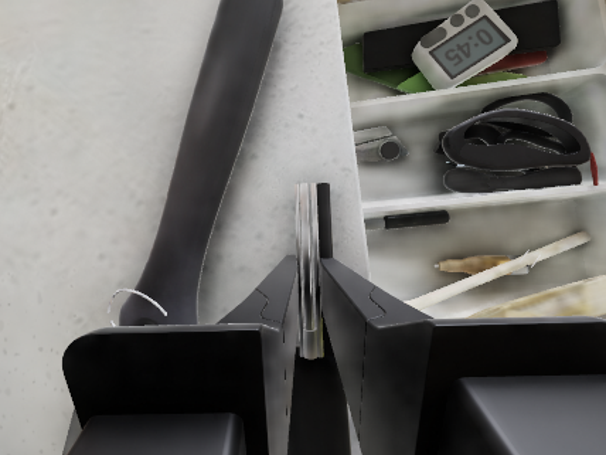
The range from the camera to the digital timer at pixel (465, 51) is 232 millimetres.
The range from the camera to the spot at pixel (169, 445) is 39 millimetres.
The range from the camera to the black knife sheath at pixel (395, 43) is 249 millimetres.
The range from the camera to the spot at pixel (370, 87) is 270 millimetres.
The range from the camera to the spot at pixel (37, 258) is 128 millimetres.
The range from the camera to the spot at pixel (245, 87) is 104 millimetres.
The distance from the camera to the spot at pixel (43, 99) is 122 millimetres.
